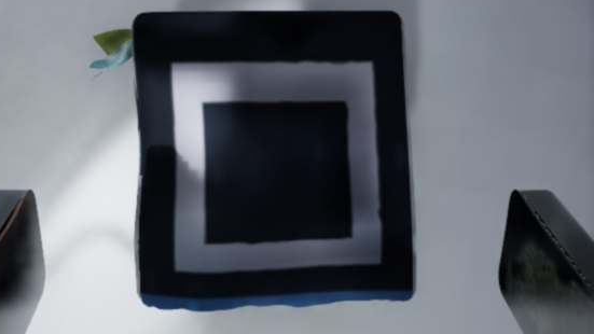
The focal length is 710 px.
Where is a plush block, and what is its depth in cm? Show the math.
Pixel: (309, 208)
Edge pixels: (246, 10), (260, 307)
Apparent span = √((260 - 246)² + (307 - 10)²) = 297 px
Real span ≈ 7.9 cm
Distance from the camera = focal length · real span / apparent span = 710 · 7.9 / 297 = 18.9 cm
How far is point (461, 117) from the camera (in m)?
0.269
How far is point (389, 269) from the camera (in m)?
0.190
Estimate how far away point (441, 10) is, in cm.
26.9
